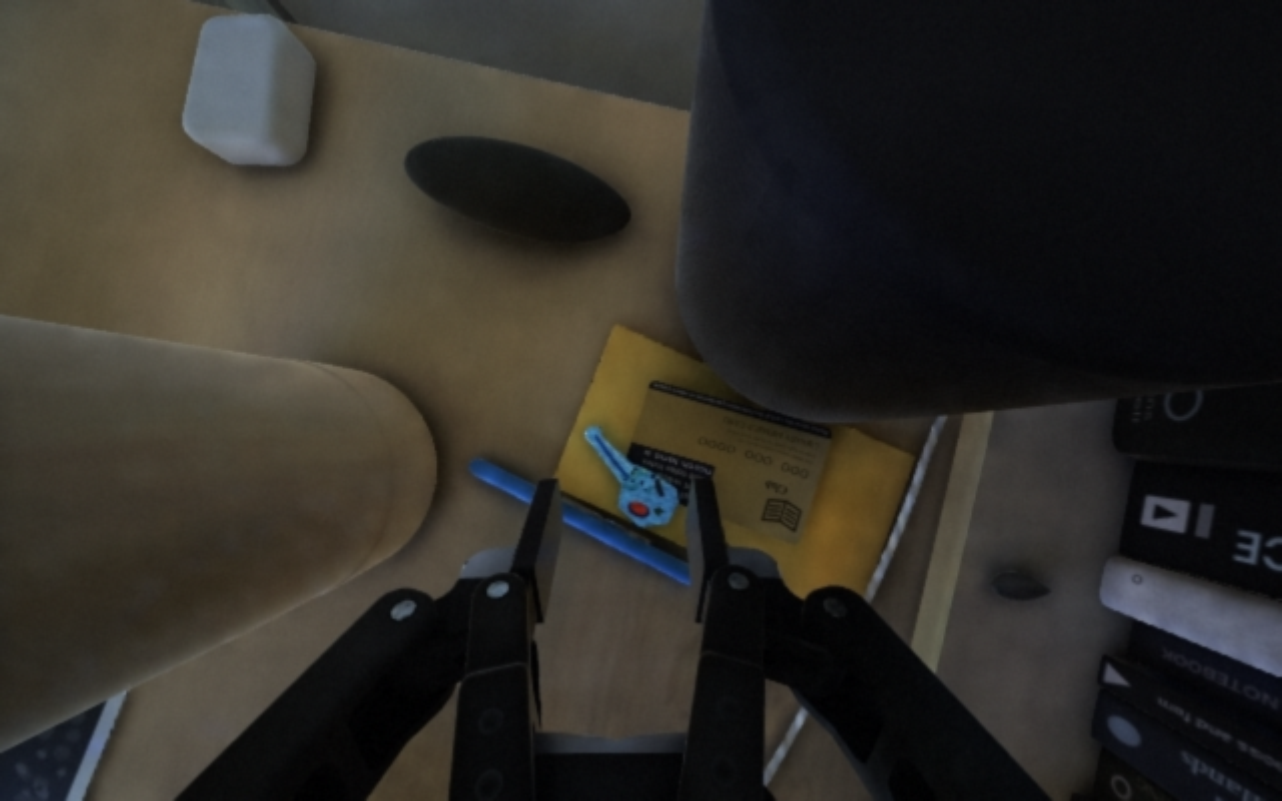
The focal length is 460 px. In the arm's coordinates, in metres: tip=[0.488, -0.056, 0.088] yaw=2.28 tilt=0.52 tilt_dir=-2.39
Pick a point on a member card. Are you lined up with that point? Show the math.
Member card: pixel (750, 455)
Spot straight below the gripper: (635, 478)
Gap right in the picture ≈ 0.052 m
Gap up in the picture ≈ 0.010 m
Picture right, in the arm's axes = (cos(yaw), sin(yaw)) = (cos(2.28), sin(2.28)) = (-0.651, 0.759)
Picture up, in the arm's axes = (-sin(yaw), cos(yaw)) = (-0.759, -0.651)
Move = gap right × picture right + gap up × picture up = 0.052 × (-0.651, 0.759) + 0.010 × (-0.759, -0.651) = (-0.041, 0.033) m
Target = tip + move = (0.488, -0.056) + (-0.041, 0.033) = (0.447, -0.023) m
Length of the move = √((-0.041)² + 0.033²) = 0.053 m
Lined up (within 0.02 m)? 0.053 ≥ 0.02, so no
